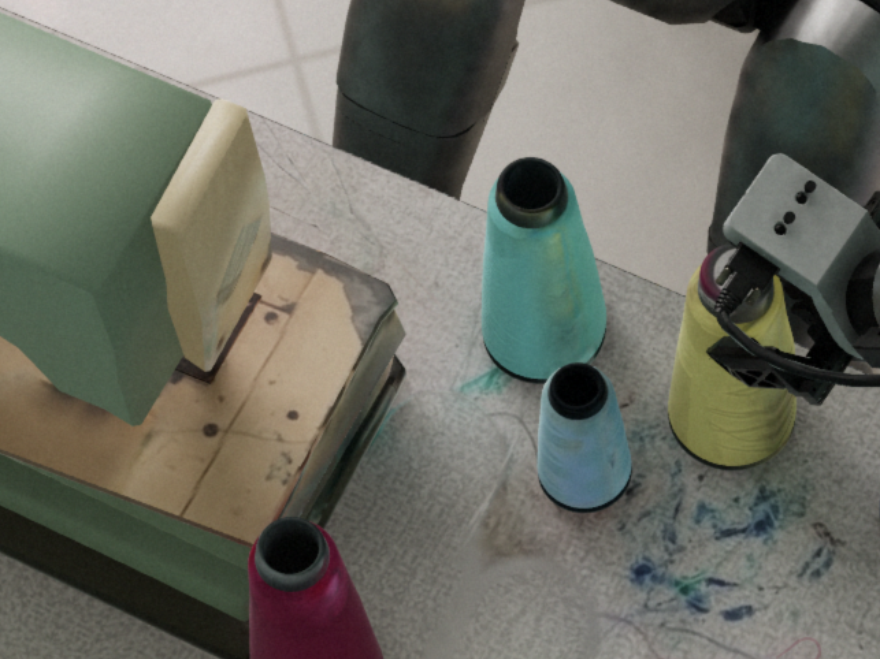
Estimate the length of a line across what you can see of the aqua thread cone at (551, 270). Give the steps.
Physical size ≈ 6.2 cm
Edges: (483, 270), (597, 270)
Apparent size = 597 - 483 = 114 px
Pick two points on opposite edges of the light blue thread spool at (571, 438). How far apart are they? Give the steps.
Physical size ≈ 4.6 cm
Edges: (538, 443), (625, 432)
Apparent size = sqrt((625 - 538)^2 + (443 - 432)^2) = 88 px
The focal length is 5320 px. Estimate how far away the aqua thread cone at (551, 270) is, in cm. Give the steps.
Distance from the camera = focal length * physical size / apparent size = 5320 * 6.2 / 114 = 289.3 cm
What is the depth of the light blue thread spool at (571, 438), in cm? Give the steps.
Distance from the camera = focal length * physical size / apparent size = 5320 * 4.6 / 88 = 278.1 cm
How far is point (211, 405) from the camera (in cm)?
278.2
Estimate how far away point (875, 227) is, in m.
2.633
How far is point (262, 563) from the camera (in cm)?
265.9
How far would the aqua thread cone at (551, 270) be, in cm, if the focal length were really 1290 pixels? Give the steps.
Distance from the camera = focal length * physical size / apparent size = 1290 * 6.2 / 114 = 70.2 cm
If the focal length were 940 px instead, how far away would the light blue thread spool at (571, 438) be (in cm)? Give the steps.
Distance from the camera = focal length * physical size / apparent size = 940 * 4.6 / 88 = 49.1 cm
